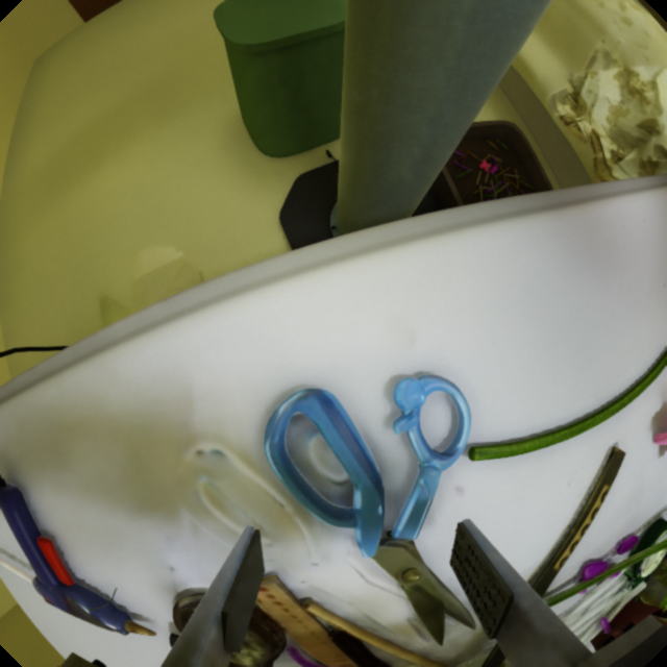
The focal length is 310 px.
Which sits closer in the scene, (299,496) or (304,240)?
(299,496)

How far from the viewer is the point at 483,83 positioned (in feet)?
0.672

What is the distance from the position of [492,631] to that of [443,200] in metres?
0.921

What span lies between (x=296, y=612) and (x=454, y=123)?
17.48 inches

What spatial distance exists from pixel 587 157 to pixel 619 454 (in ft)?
2.942

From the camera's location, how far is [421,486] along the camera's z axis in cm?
12.8

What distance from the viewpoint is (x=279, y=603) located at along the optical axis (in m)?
0.131

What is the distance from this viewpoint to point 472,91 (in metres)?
0.215

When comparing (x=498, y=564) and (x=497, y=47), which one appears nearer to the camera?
(x=498, y=564)

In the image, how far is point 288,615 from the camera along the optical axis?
0.131 meters

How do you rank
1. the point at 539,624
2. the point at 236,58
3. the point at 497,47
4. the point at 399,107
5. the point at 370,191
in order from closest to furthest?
the point at 539,624 < the point at 497,47 < the point at 399,107 < the point at 370,191 < the point at 236,58

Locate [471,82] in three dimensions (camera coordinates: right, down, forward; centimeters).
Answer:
(12.6, -22.8, 20.2)

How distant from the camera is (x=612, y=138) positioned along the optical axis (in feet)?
1.638

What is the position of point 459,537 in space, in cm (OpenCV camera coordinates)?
(5.2, 8.4, 10.3)

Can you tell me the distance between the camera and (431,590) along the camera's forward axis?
0.419ft

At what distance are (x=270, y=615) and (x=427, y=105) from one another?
42.7 centimetres

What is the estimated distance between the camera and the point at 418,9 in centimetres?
13.4
